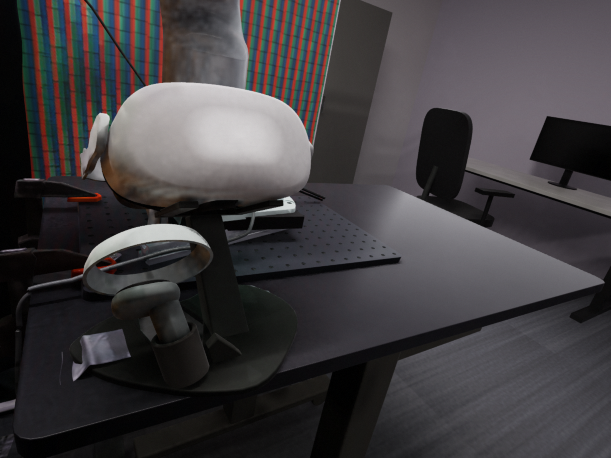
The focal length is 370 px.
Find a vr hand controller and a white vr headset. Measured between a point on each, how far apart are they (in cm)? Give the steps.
Vr hand controller: at (129, 303), depth ≈ 26.3 cm
White vr headset: at (244, 149), depth ≈ 27.6 cm
Offset in the image plane ≈ 13.9 cm
Depth offset = 27.6 − 26.3 = 1.3 cm
Distance = √(offset in the image plane² + depth offset²) = √(13.9² + 1.3²) = 14.0 cm
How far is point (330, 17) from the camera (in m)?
1.34
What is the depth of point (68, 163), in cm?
111.2
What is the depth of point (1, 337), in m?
0.37
